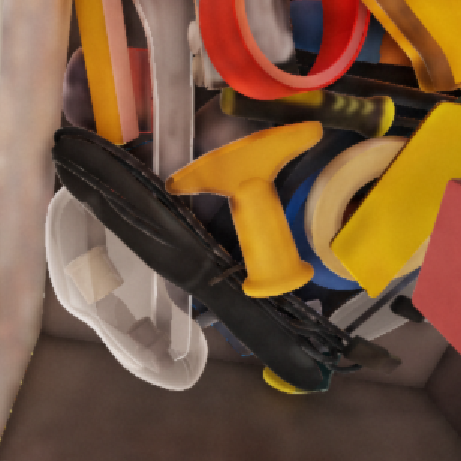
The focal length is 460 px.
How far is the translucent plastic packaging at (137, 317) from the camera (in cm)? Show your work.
Real size: about 12.2 cm
Edges: (46, 226), (198, 378)
Size in pixels = sqrt((198 - 46)^2 + (378 - 226)^2) = 215 px
Distance from the camera = focal length * real size / size in pixels = 460 * 12.2 / 215 = 26.1 cm
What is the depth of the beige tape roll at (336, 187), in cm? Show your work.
Real size: about 6.1 cm
Edges: (323, 261), (368, 139)
Size in pixels = sqrt((368 - 323)^2 + (261 - 139)^2) = 130 px
Distance from the camera = focal length * real size / size in pixels = 460 * 6.1 / 130 = 21.6 cm
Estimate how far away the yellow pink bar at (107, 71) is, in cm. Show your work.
Real size: about 2.1 cm
Edges: (87, 74), (130, 68)
Size in pixels = sqrt((130 - 87)^2 + (74 - 68)^2) = 43 px
Distance from the camera = focal length * real size / size in pixels = 460 * 2.1 / 43 = 22.5 cm
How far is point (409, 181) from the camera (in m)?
0.212
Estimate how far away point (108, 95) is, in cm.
21.7
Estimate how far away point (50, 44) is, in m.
0.187
